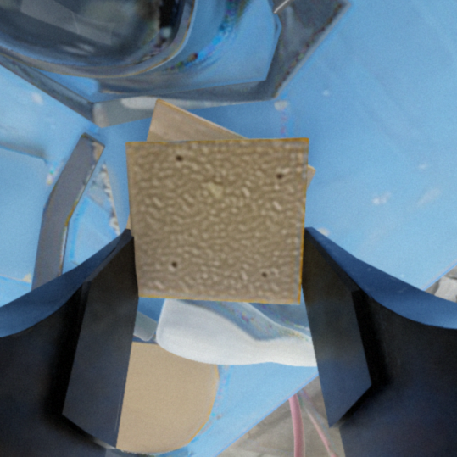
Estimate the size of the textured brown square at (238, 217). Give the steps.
Physical span ≈ 5.9 cm
Edges: (129, 212), (304, 221)
Apparent span = √((304 - 129)² + (221 - 212)²) = 175 px
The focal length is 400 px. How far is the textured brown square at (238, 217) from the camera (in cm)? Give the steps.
Distance from the camera = focal length · physical span / apparent span = 400 · 5.9 / 175 = 13.5 cm
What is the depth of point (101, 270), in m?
0.100
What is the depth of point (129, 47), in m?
0.115
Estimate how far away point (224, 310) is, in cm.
16.3
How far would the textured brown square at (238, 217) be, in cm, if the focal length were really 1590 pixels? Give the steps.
Distance from the camera = focal length · physical span / apparent span = 1590 · 5.9 / 175 = 53.6 cm
